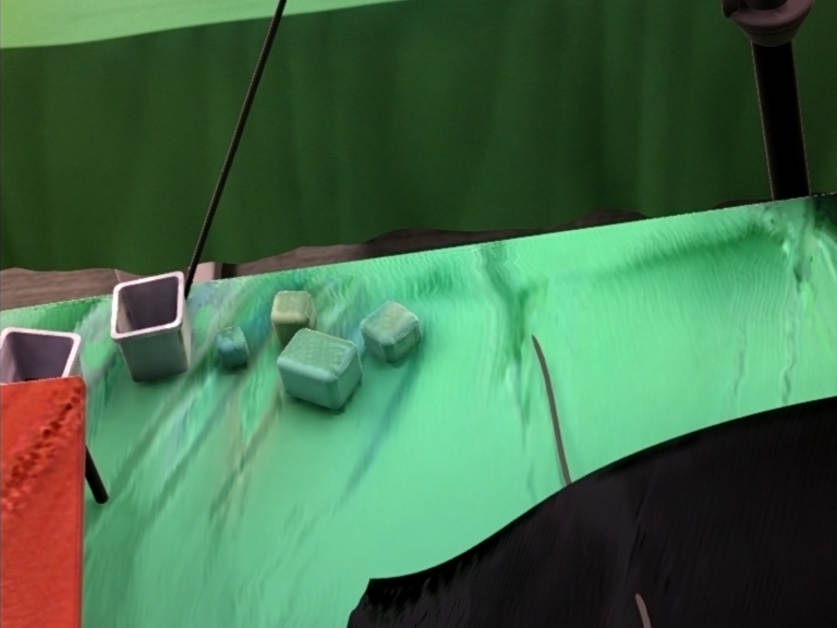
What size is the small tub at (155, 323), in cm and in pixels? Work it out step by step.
True size ≈ 6.3 cm
Opposite edges: (143, 278), (156, 378)
Size in the image = √((156 − 143)² + (378 − 278)²) = 101 px
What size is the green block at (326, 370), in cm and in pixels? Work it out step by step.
True size ≈ 5.2 cm
Opposite edges: (280, 356), (359, 380)
Size in the image = √((359 − 280)² + (380 − 356)²) = 83 px
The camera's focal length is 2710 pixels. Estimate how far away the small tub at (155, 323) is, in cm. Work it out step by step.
Depth = focal length × true size / size in the image = 2710 × 6.3 / 101 = 169.0 cm
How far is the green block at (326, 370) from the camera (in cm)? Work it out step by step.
Depth = focal length × true size / size in the image = 2710 × 5.2 / 83 = 169.8 cm
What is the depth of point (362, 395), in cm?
166.0
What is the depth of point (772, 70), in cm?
163.1
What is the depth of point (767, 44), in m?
1.607
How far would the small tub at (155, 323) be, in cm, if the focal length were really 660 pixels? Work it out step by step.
Depth = focal length × true size / size in the image = 660 × 6.3 / 101 = 41.2 cm
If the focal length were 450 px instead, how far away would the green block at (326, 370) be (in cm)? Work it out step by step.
Depth = focal length × true size / size in the image = 450 × 5.2 / 83 = 28.2 cm
